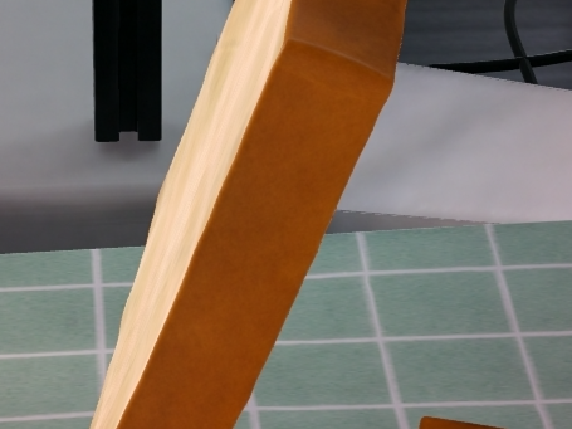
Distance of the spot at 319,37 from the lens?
13.2 inches.
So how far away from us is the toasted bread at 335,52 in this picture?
13.2 inches.
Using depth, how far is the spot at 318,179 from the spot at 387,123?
30.0 inches.
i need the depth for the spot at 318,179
13.5 inches.
